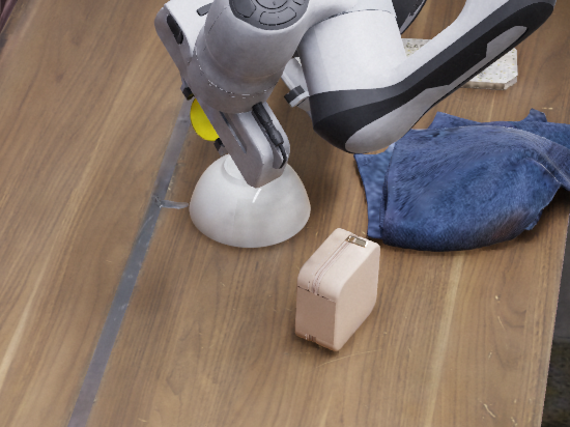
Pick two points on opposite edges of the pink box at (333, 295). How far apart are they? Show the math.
Real size ≈ 12.1 cm
Endpoints: (314, 341), (358, 237)
Size in the image = sqrt((358 - 314)^2 + (341 - 237)^2) = 113 px
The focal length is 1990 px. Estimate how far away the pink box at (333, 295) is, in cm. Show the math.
Depth = focal length * real size / size in the image = 1990 * 12.1 / 113 = 213.1 cm
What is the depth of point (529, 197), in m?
2.211
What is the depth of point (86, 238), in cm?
226.8
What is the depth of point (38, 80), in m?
2.507
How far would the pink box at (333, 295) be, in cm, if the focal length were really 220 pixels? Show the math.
Depth = focal length * real size / size in the image = 220 * 12.1 / 113 = 23.6 cm
